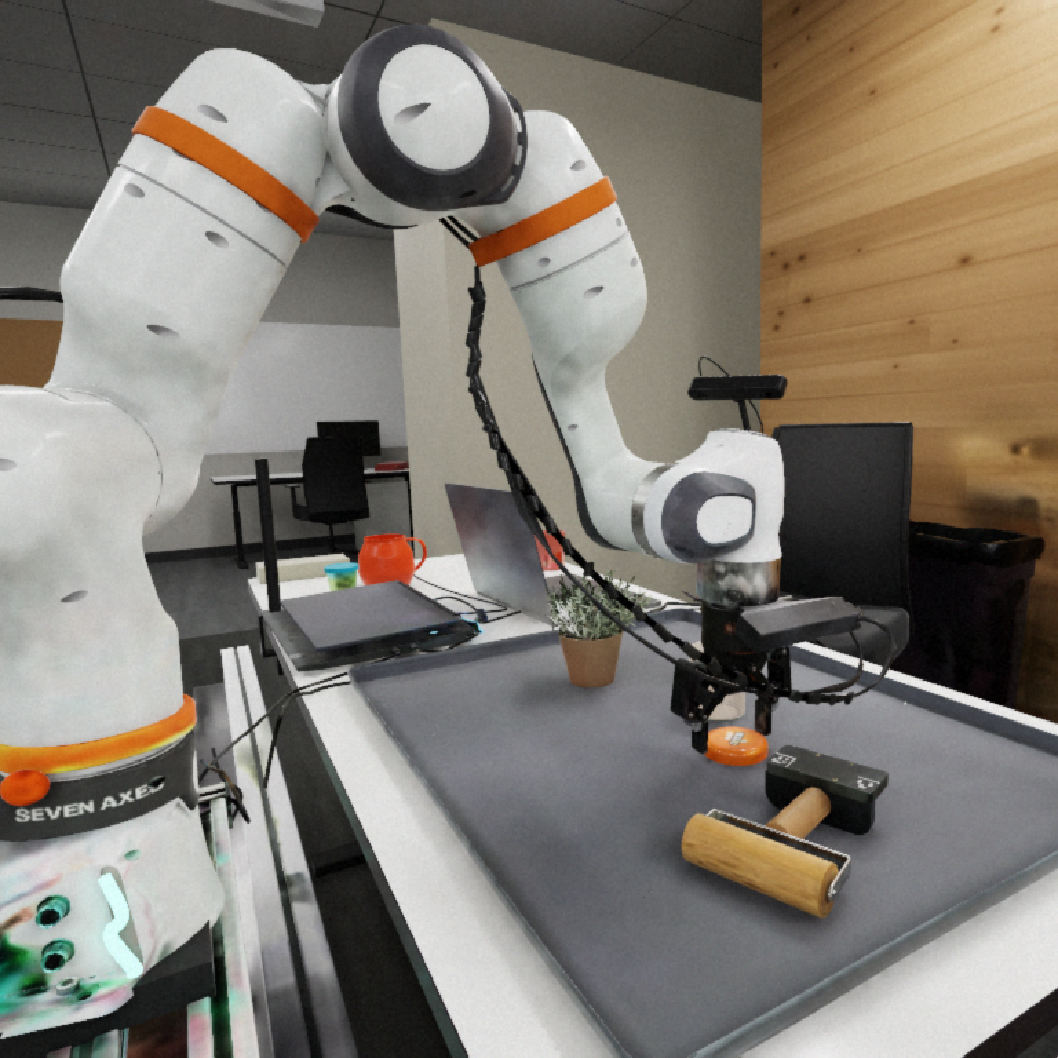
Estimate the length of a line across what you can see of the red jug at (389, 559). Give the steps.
Physical span: about 16.0 cm
Opposite edges: (358, 559), (425, 559)
Span in the image = 425 - 358 = 67 px
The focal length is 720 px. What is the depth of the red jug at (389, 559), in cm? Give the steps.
Distance = focal length * physical span / span in the image = 720 * 16.0 / 67 = 171.9 cm
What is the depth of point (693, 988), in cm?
47.3
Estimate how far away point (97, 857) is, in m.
0.466
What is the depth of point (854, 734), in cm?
84.5
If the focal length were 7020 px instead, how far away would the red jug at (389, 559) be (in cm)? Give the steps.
Distance = focal length * physical span / span in the image = 7020 * 16.0 / 67 = 1676.4 cm
